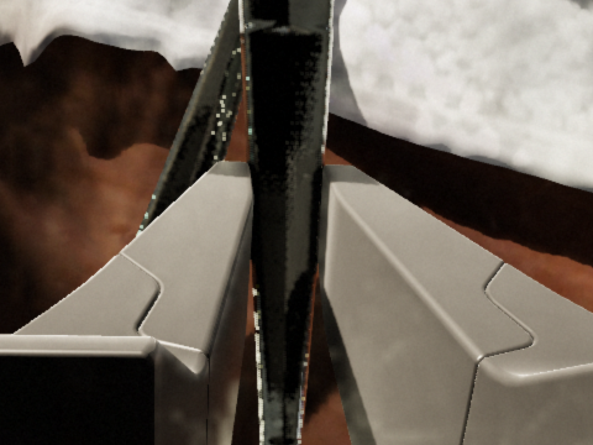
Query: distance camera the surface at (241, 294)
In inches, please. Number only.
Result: 3.4
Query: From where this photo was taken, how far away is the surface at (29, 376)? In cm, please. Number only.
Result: 3.5
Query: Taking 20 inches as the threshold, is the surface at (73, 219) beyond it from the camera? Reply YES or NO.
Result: NO
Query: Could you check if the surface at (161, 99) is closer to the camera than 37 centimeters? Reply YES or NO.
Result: YES
